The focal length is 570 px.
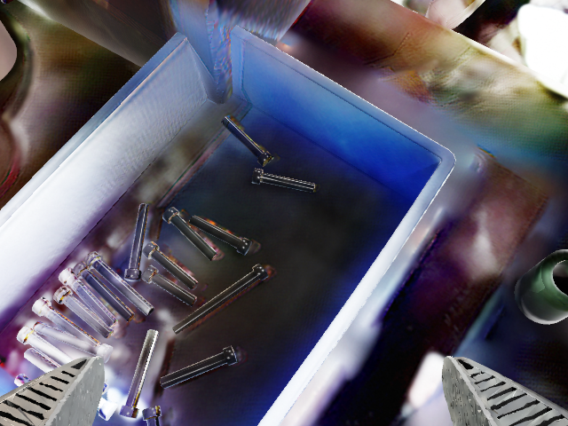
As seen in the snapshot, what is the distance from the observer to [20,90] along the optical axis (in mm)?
459

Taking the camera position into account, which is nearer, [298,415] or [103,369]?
[103,369]

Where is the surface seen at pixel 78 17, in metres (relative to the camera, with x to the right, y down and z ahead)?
(-0.163, -0.155, 0.453)

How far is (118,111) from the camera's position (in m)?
0.368

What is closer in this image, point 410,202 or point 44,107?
point 410,202

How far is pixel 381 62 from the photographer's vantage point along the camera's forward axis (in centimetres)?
47.5

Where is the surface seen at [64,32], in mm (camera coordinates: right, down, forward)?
(-186, -153, 484)

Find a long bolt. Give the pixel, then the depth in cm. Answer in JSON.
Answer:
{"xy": [140, 224], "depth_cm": 39.6}

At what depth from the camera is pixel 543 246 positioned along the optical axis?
411 millimetres

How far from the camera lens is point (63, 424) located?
0.132 metres

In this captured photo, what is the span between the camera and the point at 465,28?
124.9cm

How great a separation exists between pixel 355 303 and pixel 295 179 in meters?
0.125

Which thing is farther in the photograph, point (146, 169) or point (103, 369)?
point (146, 169)

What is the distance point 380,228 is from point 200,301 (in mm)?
133

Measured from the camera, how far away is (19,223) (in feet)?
1.129

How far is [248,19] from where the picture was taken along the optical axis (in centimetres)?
40.1

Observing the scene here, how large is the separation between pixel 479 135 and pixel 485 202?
0.191 ft

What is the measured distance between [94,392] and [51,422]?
0.025m
